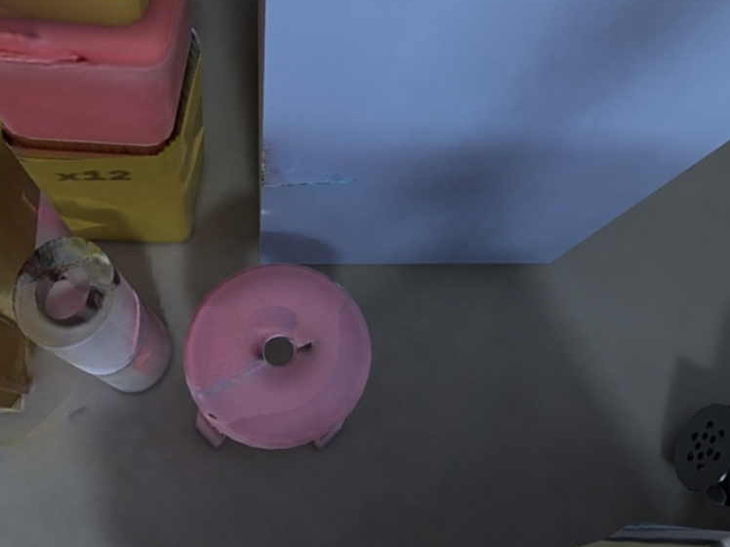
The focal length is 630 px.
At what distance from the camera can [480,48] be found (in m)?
0.516

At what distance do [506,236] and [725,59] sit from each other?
0.439 m

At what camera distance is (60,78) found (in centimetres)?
53.7

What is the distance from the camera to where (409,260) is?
1059 millimetres

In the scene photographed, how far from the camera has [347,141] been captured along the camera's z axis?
0.650 meters

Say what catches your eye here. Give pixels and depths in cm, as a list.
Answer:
- pink stool [275,394]: 73.5 cm
- pink storage tub [21,85]: 54.7 cm
- cylinder [138,378]: 87.4 cm

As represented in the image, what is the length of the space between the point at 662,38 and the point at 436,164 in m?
0.257

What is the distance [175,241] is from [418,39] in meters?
0.624

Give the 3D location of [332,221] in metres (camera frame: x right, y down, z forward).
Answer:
(-0.045, -0.071, 0.864)

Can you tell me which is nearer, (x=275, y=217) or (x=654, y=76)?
(x=654, y=76)

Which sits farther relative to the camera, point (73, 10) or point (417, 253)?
point (417, 253)

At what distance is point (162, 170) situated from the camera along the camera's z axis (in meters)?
0.724

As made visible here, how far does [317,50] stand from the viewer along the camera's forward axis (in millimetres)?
501

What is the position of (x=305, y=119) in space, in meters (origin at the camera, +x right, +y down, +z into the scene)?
(-0.057, -0.148, 0.601)

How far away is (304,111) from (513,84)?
0.624ft

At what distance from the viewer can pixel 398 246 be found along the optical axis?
0.982 m

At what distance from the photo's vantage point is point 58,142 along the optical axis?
66.7 cm

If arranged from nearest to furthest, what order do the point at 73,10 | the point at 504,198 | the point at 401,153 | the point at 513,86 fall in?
the point at 73,10
the point at 513,86
the point at 401,153
the point at 504,198
